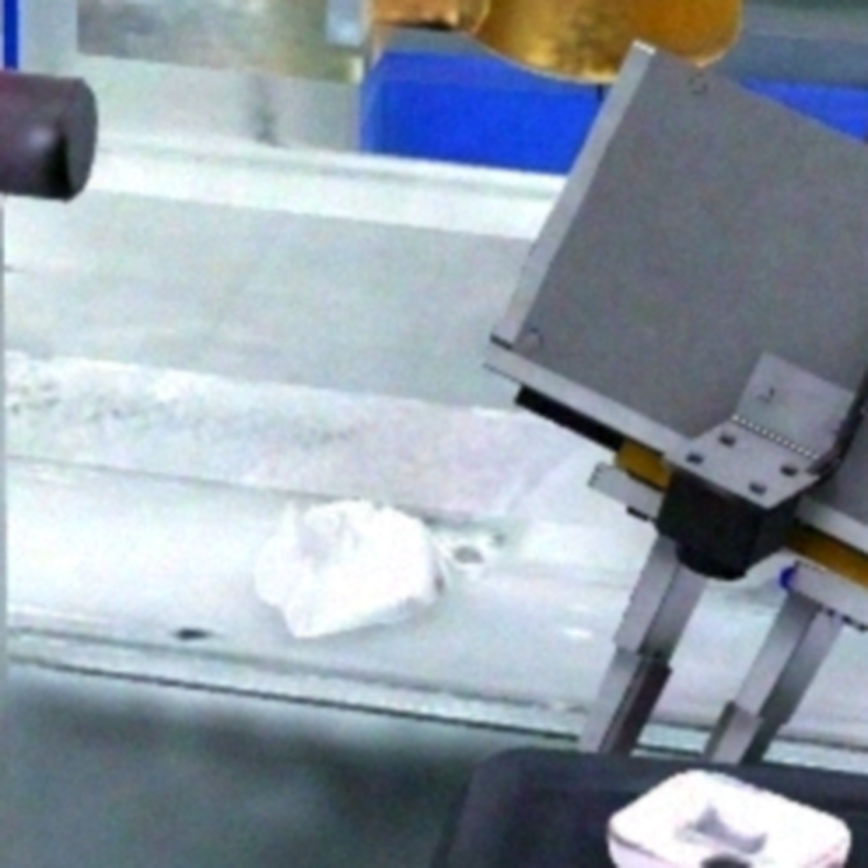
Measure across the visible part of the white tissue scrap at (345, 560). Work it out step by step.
True size: about 4.9 cm
Edge pixels: (255, 577), (437, 543)
Size in the image = sqrt((437 - 255)^2 + (577 - 543)^2) = 185 px
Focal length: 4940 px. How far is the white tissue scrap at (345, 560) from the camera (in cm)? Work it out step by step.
Depth = focal length * true size / size in the image = 4940 * 4.9 / 185 = 130.8 cm
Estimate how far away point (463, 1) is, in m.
1.196
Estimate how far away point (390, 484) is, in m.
1.351
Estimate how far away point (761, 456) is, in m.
1.096
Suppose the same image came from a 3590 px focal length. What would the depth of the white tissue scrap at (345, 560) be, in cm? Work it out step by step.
Depth = focal length * true size / size in the image = 3590 * 4.9 / 185 = 95.1 cm
